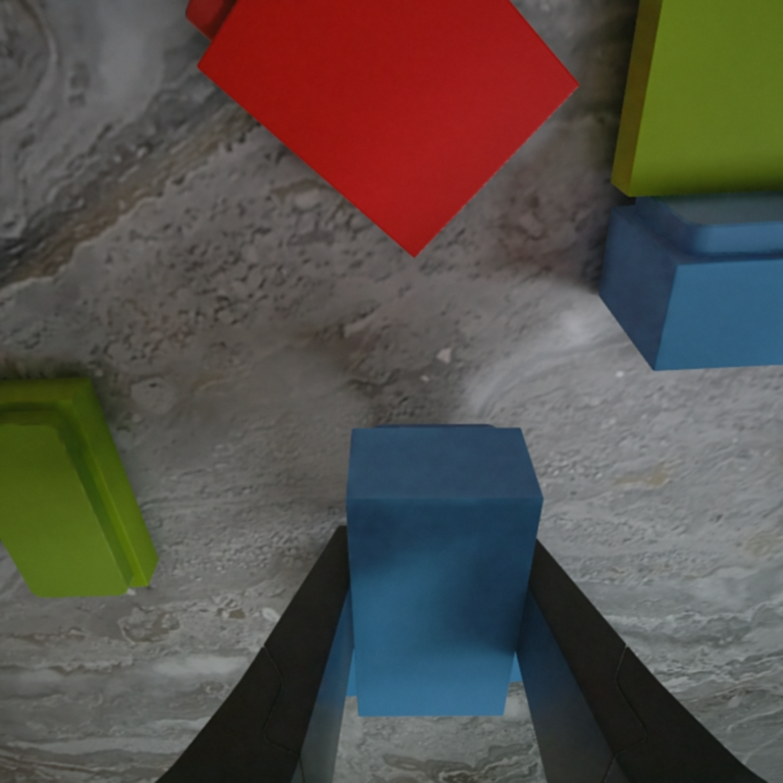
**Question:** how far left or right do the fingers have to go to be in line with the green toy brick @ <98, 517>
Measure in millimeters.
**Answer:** 79 left

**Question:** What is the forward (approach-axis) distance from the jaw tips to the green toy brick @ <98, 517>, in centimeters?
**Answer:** 1.6

